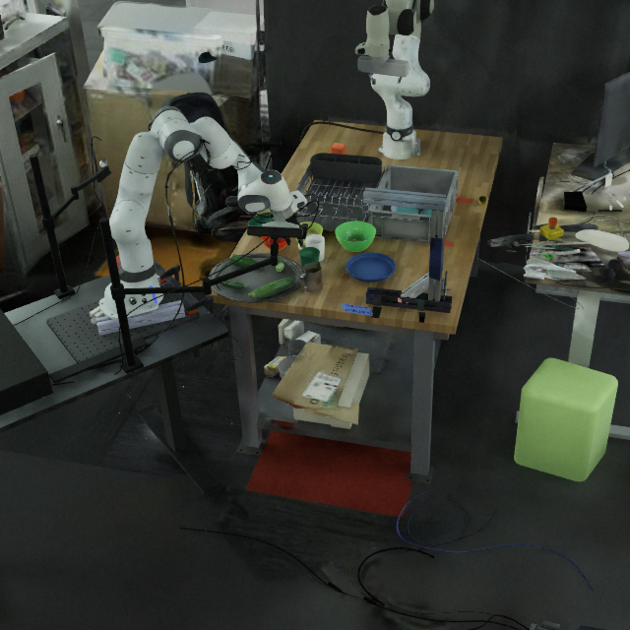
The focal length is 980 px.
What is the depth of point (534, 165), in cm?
463.5
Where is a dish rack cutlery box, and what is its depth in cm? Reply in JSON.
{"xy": [325, 170], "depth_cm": 410.7}
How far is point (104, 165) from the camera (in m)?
3.686
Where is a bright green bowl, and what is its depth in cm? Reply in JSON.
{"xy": [360, 231], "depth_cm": 383.4}
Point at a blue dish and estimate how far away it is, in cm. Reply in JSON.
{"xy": [371, 269], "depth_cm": 366.5}
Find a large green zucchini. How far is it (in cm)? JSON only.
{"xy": [265, 289], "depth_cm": 351.5}
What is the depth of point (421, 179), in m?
4.076
